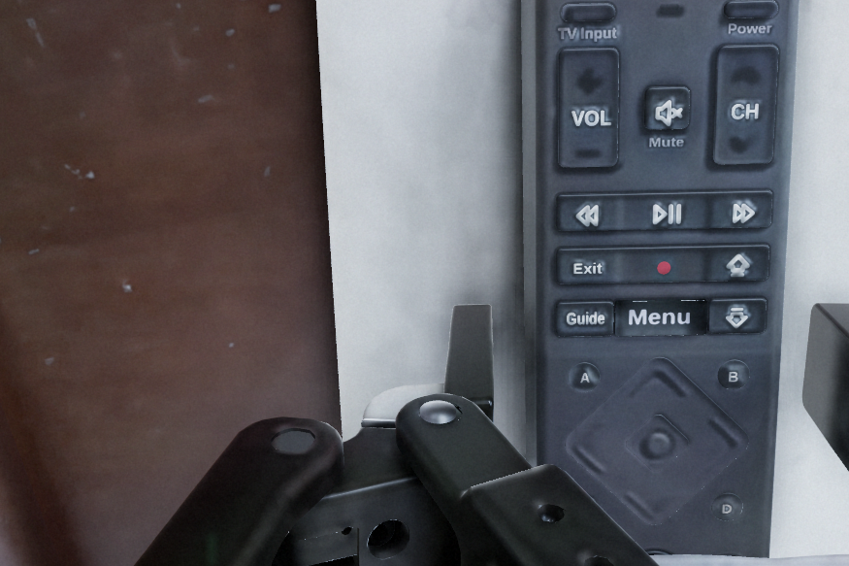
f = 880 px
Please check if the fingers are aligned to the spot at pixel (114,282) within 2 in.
no

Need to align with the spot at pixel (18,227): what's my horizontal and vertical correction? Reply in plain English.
Move 5 in to the left and 1 in up to align with the spot at pixel (18,227).

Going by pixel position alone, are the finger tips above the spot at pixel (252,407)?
Yes.

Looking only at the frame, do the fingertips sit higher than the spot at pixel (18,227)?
No.

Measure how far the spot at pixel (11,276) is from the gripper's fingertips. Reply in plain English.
I'd put it at 5 in.

